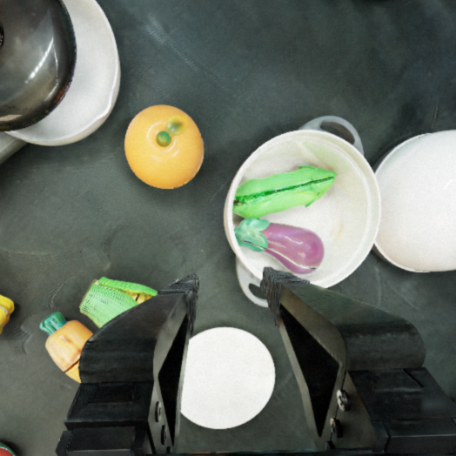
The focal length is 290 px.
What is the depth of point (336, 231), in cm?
26.2
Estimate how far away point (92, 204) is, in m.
0.25
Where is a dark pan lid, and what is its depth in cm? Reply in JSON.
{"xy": [0, 33], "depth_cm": 18.6}
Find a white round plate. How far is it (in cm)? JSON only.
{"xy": [218, 399], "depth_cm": 28.0}
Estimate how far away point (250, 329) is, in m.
0.28
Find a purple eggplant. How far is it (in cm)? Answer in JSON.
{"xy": [294, 239], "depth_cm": 23.4}
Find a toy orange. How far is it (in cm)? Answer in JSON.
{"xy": [149, 143], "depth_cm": 19.8}
